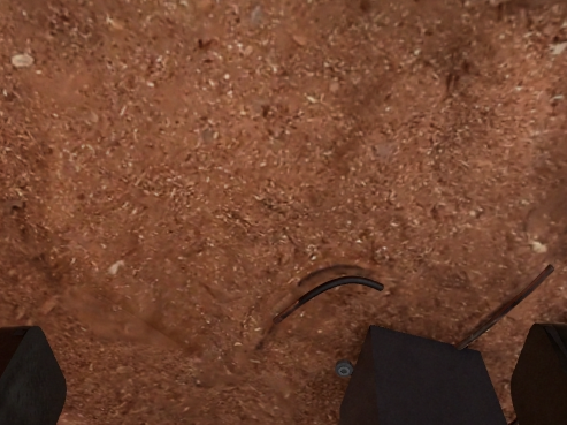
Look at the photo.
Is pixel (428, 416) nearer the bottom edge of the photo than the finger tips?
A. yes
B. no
A. yes
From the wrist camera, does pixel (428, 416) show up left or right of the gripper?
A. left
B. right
B. right
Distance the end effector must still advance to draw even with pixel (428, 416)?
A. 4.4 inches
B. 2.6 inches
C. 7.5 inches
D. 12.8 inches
C. 7.5 inches
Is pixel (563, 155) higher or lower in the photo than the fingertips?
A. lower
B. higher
B. higher
